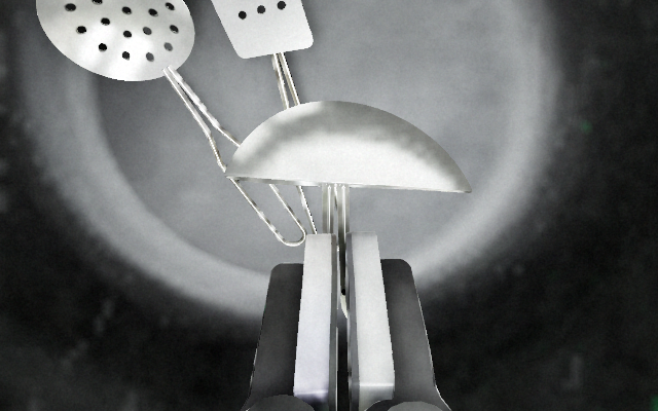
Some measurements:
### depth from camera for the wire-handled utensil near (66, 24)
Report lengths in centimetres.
Approximately 15.9 cm

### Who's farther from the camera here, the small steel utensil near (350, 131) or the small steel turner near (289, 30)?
The small steel turner

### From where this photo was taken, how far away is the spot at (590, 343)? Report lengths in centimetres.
Approximately 16.2 cm

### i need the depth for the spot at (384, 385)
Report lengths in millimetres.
Approximately 65 mm

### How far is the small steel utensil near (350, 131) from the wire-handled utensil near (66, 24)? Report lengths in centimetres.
Approximately 15.0 cm

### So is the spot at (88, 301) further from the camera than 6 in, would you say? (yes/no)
Yes

